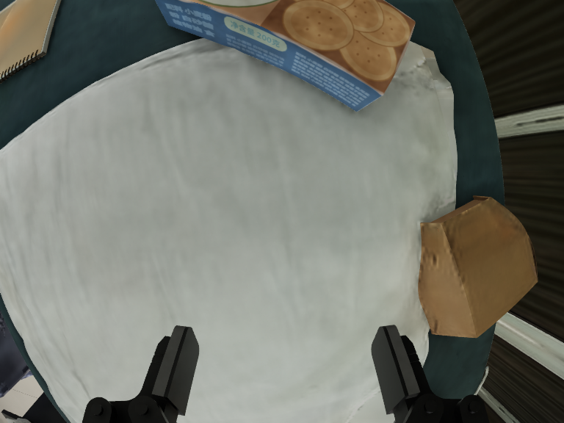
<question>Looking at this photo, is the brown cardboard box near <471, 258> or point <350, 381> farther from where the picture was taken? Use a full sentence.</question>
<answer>Of the brown cardboard box near <471, 258> and point <350, 381>, the more distant from the viewpoint is point <350, 381>.</answer>
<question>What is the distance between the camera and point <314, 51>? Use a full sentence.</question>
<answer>The distance from the camera to point <314, 51> is 147 millimeters.</answer>
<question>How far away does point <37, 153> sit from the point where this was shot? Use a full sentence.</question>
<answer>Looking through the camera, point <37, 153> is about 176 millimeters away.</answer>
